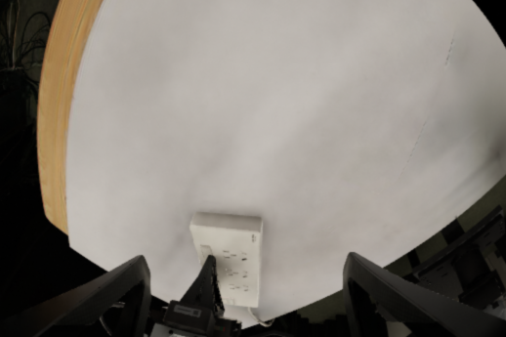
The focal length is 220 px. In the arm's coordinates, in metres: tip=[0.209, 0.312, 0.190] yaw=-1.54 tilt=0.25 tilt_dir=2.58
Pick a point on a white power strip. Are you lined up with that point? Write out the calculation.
White power strip: at (241, 282)
Where the gripper would land: (266, 138)
Gap right in the picture ~ -0.027 m
Gap up in the picture ~ -0.221 m
Picture right, in the arm's axes = (cos(yaw), sin(yaw)) = (cos(-1.54), sin(-1.54)) = (0.031, -1.000)
Picture up, in the arm's axes = (-sin(yaw), cos(yaw)) = (1.000, 0.031)
Move = gap right * picture right + gap up * picture up = -0.027 * (0.031, -1.000) + (-0.221) * (1.000, 0.031) = (-0.222, 0.020) m
Goal = tip + move = (0.209, 0.312) + (-0.222, 0.020) = (-0.013, 0.332) m
Distance to move = sqrt((-0.222)**2 + 0.020**2) = 0.223 m
Lined up (within 0.02 m)? 0.223 >= 0.02, so no
